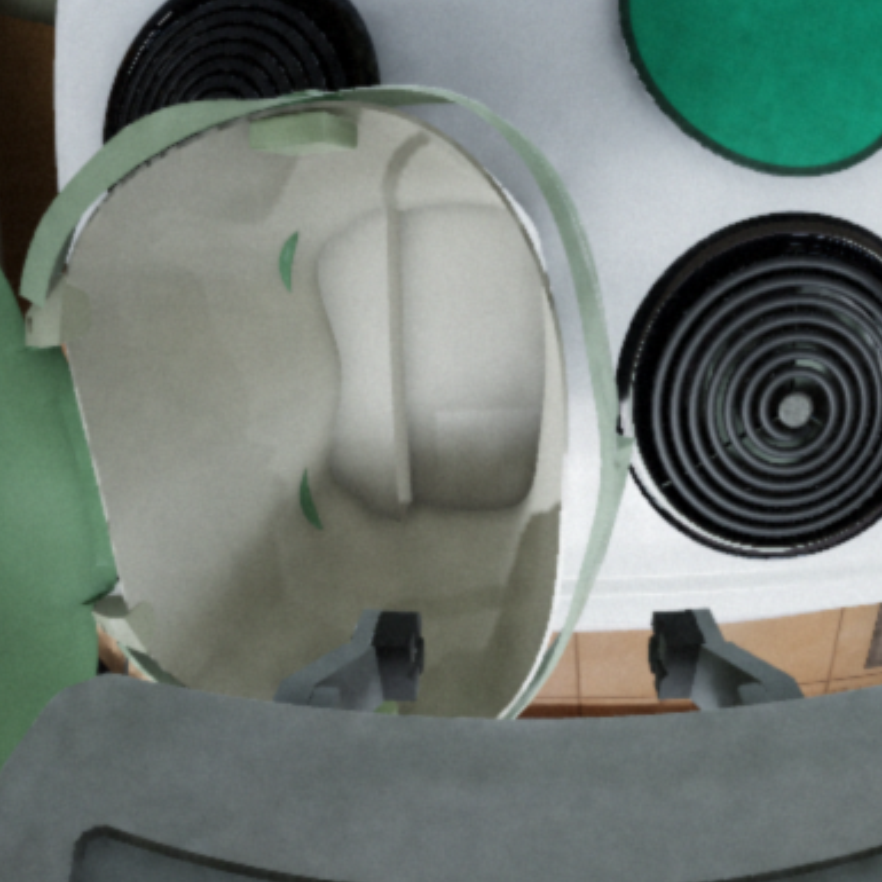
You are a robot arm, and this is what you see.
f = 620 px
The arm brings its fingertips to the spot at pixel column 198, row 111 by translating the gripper 0.11 meters left, 0.14 meters up and 0.05 meters forward.
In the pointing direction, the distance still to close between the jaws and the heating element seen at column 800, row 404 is 0.23 meters.
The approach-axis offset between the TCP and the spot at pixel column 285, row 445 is 0.18 meters.
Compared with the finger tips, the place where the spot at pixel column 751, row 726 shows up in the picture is lower.
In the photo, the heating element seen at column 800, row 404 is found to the right of the gripper.
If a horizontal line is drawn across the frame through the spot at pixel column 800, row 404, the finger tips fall below it.
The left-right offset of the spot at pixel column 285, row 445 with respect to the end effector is 0.14 meters left.
